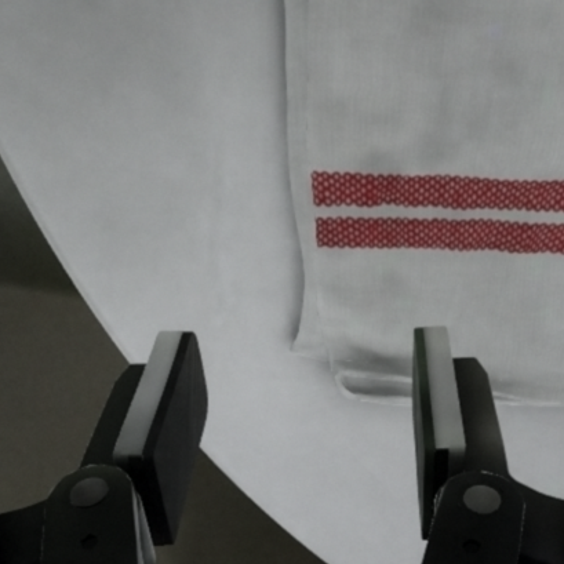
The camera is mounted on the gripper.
The camera depth at pixel (364, 282) is 241 millimetres.
The z-distance from the camera to pixel (473, 350) is 251 millimetres.
When pixel (532, 54) and pixel (317, 373) are compared by distance to the camera, the closer is pixel (532, 54).
From pixel (215, 135) to pixel (192, 486) it is 1238 millimetres.
Between pixel (192, 486) and pixel (215, 135), the one more in the foreground is pixel (215, 135).
The camera is separated from pixel (237, 35) by 211 millimetres.
Pixel (364, 282) and pixel (532, 54) sit about 86 millimetres from each other.
